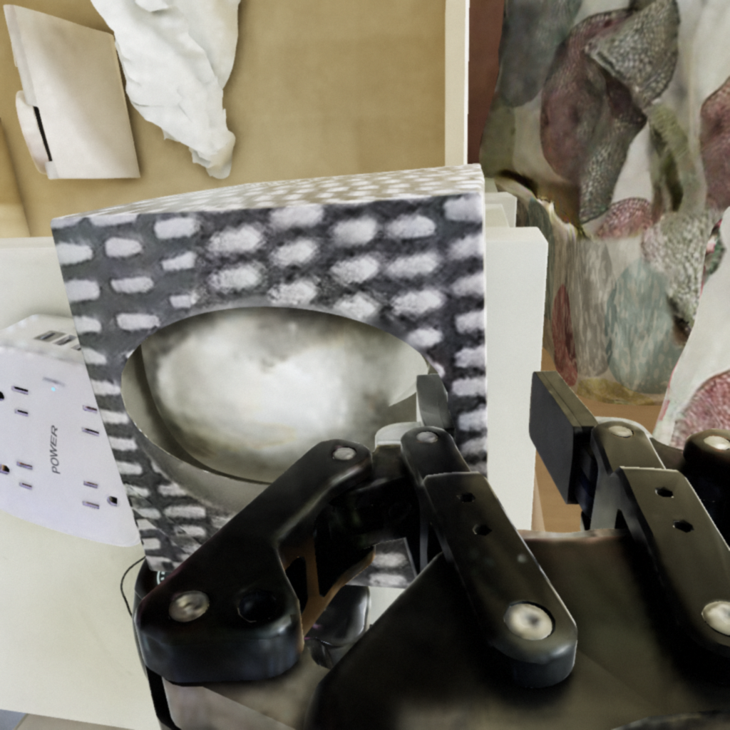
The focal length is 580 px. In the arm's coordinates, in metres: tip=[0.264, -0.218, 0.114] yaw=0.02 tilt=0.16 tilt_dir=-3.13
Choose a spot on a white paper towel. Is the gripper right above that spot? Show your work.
White paper towel: at (160, 38)
Going straight down, the gripper lands at: (484, 351)
Error right in the picture ≈ -0.200 m
Error up in the picture ≈ 0.138 m
Picture right, in the arm's axes = (cos(yaw), sin(yaw)) = (cos(0.02), sin(0.02)) = (1.000, 0.020)
Picture up, in the arm's axes = (-sin(yaw), cos(yaw)) = (-0.020, 1.000)
Move = error right * picture right + error up * picture up = -0.200 * (1.000, 0.020) + 0.138 * (-0.020, 1.000) = (-0.203, 0.134) m
Target = tip + move = (0.264, -0.218) + (-0.203, 0.134) = (0.061, -0.084) m
Length of the move = sqrt((-0.203)^2 + 0.134^2) = 0.243 m
Lined up (within 0.02 m)? 0.243 >= 0.02, so no
